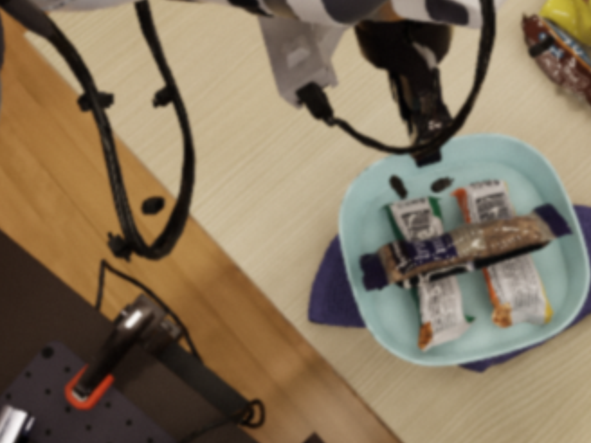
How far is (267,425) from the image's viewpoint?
178.5 centimetres

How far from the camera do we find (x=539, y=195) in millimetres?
990

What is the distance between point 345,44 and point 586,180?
271 mm

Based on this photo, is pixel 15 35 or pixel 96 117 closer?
pixel 96 117

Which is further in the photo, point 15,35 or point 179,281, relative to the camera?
point 15,35

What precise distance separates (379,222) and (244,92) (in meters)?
0.259

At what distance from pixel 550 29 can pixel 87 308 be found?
504 millimetres

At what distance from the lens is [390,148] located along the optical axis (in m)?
0.776

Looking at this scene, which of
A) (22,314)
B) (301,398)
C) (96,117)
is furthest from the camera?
(301,398)

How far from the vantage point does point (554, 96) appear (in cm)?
114.2

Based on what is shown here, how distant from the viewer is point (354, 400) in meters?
1.780

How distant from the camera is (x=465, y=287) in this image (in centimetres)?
96.8

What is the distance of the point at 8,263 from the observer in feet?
3.711

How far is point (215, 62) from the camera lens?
1.205m

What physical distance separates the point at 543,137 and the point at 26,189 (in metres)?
1.082

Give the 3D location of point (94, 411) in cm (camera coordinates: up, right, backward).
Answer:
(-16.6, -17.5, -105.5)

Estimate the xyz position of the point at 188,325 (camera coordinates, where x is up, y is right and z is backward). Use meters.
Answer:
(-0.159, -0.164, -1.856)
